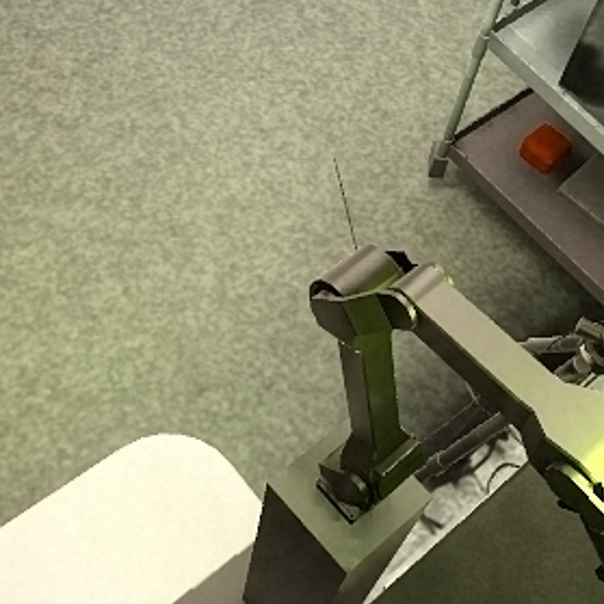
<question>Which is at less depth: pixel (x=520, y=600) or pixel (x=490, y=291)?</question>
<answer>pixel (x=520, y=600)</answer>
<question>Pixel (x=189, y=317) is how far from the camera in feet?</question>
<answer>7.3 feet</answer>
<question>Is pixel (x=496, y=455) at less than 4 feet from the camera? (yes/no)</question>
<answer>no</answer>
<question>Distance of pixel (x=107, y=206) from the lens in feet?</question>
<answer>7.8 feet</answer>
